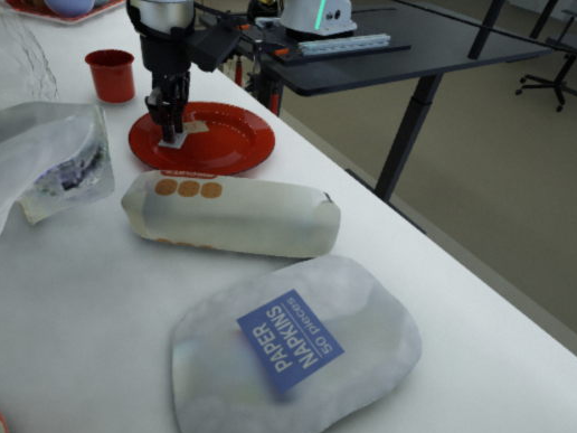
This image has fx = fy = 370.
In terms of distance to the camera, between point column 172, row 395 and point column 446, row 59 the larger belongs to point column 446, row 59.
In terms of distance to the camera, between the biscuit packet at pixel column 227, row 216 and the blue bowl at pixel column 64, row 3 the larger belongs to the blue bowl.
In terms of distance to the camera, between the red cup at pixel column 107, row 73 and point column 497, row 231 the larger belongs to point column 497, row 231.
In terms of distance to the camera, between point column 243, row 195 and point column 125, row 404 the larger belongs to point column 243, row 195.
In terms of distance to the camera, between point column 519, row 255 and point column 37, row 385 the larger belongs to point column 519, row 255.
A straight line from the red cup at pixel column 107, row 73 to the blue bowl at pixel column 64, row 3 would be 543 millimetres long.
The distance of the biscuit packet at pixel column 227, row 216 from point column 37, row 385 is about 257 millimetres.
